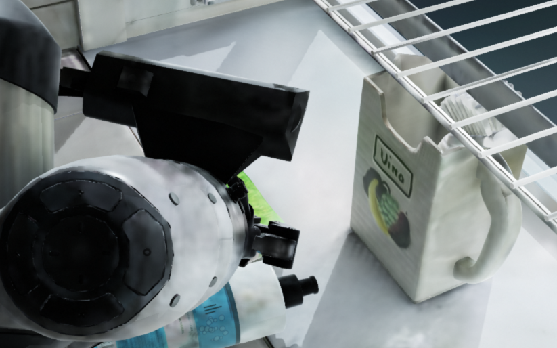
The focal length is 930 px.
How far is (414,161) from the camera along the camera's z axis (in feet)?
2.411

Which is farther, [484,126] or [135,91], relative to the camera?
[484,126]

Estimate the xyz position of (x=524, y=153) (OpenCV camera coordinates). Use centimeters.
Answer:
(19.9, -1.7, 74.8)

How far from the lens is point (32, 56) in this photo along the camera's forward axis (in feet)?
1.469

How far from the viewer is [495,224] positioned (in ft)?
2.389

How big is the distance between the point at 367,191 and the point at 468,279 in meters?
0.116

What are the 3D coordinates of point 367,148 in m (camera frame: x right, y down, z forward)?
(0.077, -0.022, 0.801)

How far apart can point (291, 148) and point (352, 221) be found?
1.102ft

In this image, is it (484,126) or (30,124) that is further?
(484,126)

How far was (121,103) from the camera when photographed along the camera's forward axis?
558 mm

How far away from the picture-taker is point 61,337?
15.25 inches

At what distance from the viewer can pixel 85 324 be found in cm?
38.4

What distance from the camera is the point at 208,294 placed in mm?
500

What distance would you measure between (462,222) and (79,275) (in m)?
0.451

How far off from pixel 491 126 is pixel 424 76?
6.84 inches

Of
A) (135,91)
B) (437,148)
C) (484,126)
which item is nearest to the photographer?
(135,91)

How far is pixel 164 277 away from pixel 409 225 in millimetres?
414

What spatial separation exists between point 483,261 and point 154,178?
1.386 ft

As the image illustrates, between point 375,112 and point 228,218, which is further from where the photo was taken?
point 375,112

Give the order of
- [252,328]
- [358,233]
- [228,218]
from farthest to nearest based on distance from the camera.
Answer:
1. [358,233]
2. [252,328]
3. [228,218]

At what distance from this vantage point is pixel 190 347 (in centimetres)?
73.6

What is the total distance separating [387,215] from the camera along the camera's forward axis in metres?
0.806

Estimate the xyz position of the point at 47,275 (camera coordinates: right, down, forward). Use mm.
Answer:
(-95, 42, 382)
